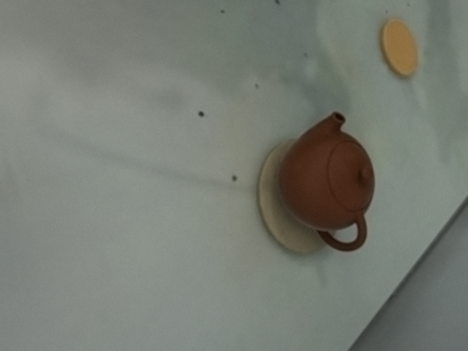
Operator: Exceeds 0.7 inches in width: the teapot lid? Answer in JSON.
Robot: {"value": true}
Operator: Measure the teapot lid for me, longest side. Use inches. Roughly is fine. Answer in JSON.
Robot: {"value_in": 2}
Operator: As seen in the photo, which lies farther from the camera: the wooden coaster at (398, 49) or the teapot lid? Answer in JSON.
Robot: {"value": "wooden coaster"}
Operator: Depth estimate for the brown teapot at (304, 179), please. Use inches. Roughly is fine. Answer in JSON.
Robot: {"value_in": 14}
